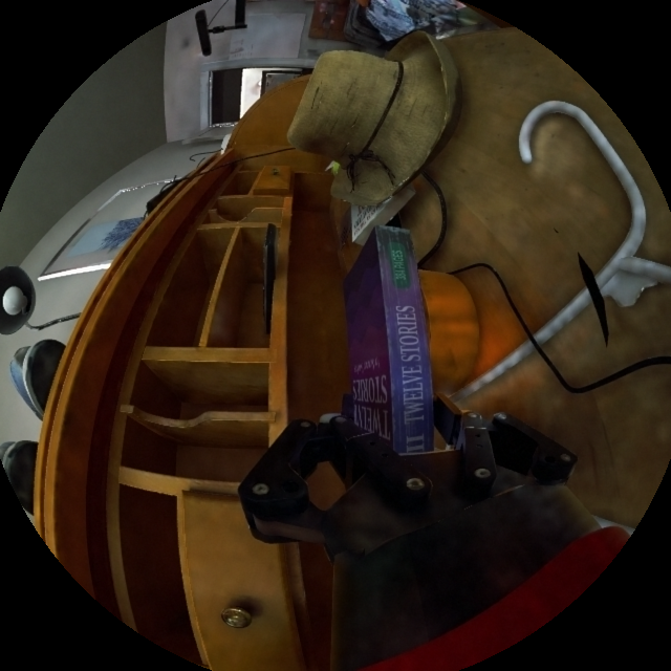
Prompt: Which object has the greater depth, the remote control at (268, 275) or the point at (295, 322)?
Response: It would be the point at (295, 322).

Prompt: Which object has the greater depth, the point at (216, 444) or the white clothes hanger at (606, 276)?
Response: It would be the point at (216, 444).

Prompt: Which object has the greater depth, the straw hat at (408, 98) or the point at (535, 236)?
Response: It would be the straw hat at (408, 98).

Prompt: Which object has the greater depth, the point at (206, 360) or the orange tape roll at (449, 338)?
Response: It would be the point at (206, 360).

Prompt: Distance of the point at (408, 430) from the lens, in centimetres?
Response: Looks like 14.4 cm.

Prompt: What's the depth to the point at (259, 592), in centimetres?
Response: The depth is 10.5 cm.

